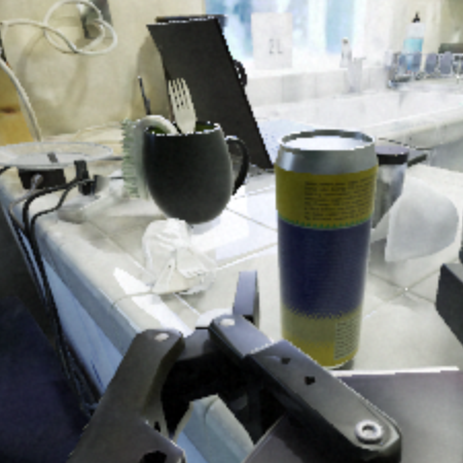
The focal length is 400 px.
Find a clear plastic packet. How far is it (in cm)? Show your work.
Pixel: (177, 250)
Endpoints: (146, 257), (213, 260)
Span in the image = √((213 - 146)² + (260 - 257)²) = 67 px
Physical span ≈ 6.7 cm
Distance = focal length · physical span / span in the image = 400 · 6.7 / 67 = 40.0 cm
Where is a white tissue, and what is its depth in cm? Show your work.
Pixel: (414, 231)
Endpoints: (396, 261), (443, 193)
Span in the image = √((443 - 396)² + (261 - 193)²) = 83 px
Physical span ≈ 6.8 cm
Distance = focal length · physical span / span in the image = 400 · 6.8 / 83 = 32.8 cm
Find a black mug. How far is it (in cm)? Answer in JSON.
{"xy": [202, 161], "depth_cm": 43.9}
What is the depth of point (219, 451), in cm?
24.7
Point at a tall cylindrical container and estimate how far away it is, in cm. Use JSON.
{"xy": [330, 217], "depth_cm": 20.9}
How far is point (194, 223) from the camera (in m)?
0.486
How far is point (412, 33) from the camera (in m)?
1.536
